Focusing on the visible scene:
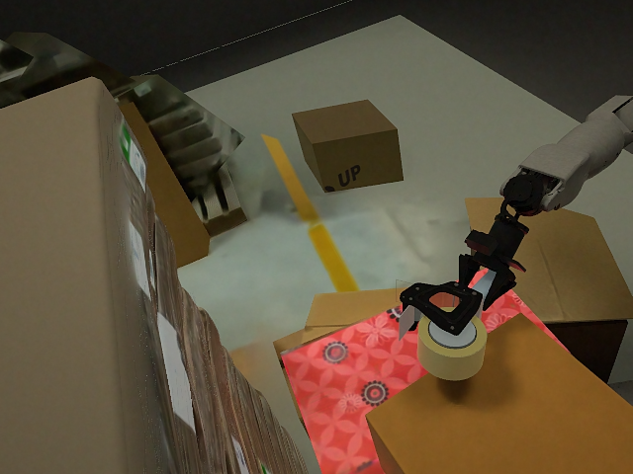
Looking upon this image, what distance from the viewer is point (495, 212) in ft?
5.444

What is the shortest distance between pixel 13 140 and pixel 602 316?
1.359 m

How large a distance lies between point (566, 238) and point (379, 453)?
0.963 metres

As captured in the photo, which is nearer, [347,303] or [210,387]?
[210,387]

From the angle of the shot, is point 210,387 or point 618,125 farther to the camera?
point 618,125

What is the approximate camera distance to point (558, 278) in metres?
1.408

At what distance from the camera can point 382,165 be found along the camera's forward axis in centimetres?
279.2

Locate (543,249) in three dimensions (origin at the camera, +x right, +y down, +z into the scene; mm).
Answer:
(693, 38, 1501)

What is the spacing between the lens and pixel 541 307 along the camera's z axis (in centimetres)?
134.8

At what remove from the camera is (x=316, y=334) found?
164.3 cm

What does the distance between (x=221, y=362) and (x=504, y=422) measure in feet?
1.781

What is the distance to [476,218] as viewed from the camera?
1.655 metres

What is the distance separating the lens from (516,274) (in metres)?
1.449

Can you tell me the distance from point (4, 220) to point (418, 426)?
0.676 meters

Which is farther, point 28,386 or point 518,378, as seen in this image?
point 518,378

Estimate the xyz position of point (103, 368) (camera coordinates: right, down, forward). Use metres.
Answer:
(-0.145, 0.090, 0.334)

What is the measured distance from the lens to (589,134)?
971mm
